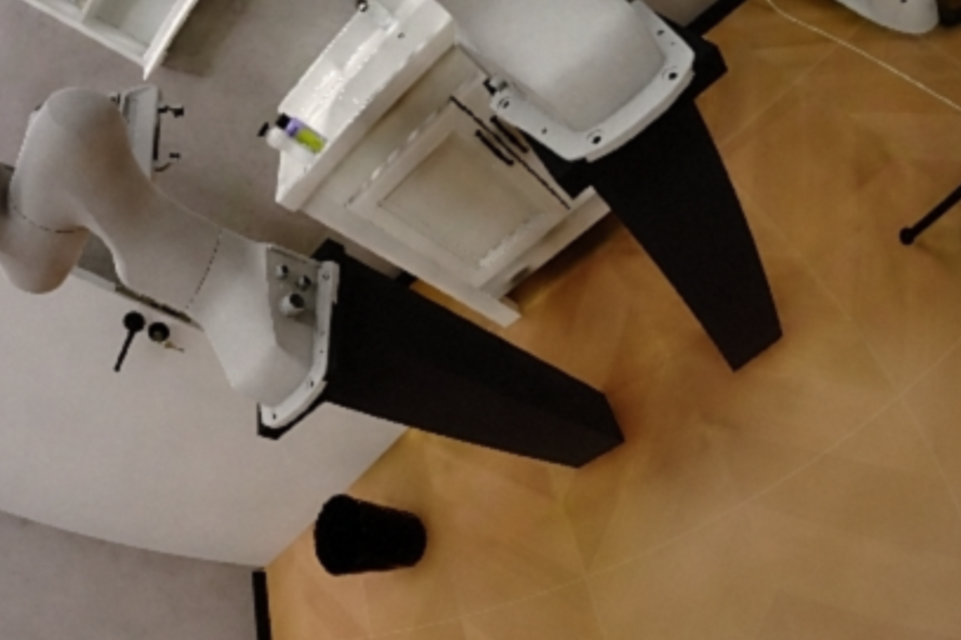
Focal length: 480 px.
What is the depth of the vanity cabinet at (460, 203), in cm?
112.2
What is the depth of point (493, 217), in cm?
111.6
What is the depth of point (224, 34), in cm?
106.6
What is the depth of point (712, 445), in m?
0.869
